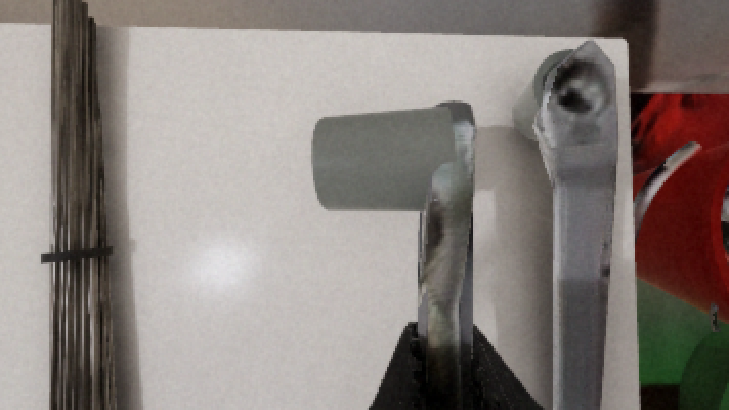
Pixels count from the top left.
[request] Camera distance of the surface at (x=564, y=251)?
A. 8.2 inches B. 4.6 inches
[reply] B
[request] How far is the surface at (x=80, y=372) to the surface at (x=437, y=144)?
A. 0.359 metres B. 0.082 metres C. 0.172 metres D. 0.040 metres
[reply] C
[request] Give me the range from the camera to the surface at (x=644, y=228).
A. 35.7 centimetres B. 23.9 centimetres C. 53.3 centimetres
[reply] A
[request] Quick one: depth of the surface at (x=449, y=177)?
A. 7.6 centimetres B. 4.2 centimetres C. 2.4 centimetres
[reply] A
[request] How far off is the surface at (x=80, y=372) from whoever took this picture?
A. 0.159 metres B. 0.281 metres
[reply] A
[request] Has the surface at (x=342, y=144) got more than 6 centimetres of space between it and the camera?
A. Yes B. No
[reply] A
